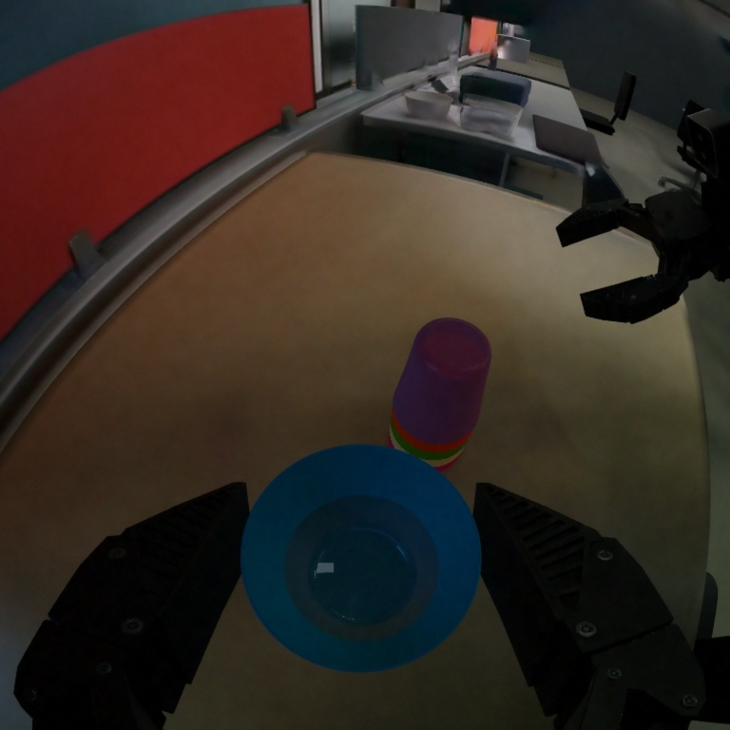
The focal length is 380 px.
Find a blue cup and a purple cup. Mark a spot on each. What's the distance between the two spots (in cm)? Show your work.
Blue cup: at (374, 598), depth ~ 13.2 cm
Purple cup: at (434, 380), depth ~ 25.3 cm
Offset across the image ~ 9.4 cm
Depth offset = 25.3 - 13.2 = 12.1 cm
Distance = sqrt(offset across the image**2 + depth offset**2) = sqrt(9.4**2 + 12.1**2) = 15.3 cm
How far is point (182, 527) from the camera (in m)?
0.09
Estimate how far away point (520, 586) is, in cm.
7.6
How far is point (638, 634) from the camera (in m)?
0.04
